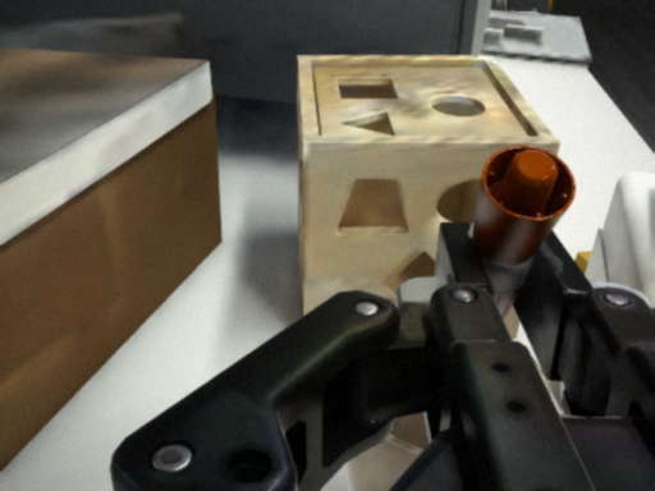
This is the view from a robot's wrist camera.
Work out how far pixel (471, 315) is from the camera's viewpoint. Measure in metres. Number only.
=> 0.12
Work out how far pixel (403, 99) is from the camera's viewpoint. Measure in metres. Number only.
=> 0.42
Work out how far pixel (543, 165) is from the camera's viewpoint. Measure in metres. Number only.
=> 0.13
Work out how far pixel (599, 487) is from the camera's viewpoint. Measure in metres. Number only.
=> 0.08
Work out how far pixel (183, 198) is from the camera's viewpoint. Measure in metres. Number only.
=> 0.46
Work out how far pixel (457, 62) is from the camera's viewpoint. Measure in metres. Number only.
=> 0.47
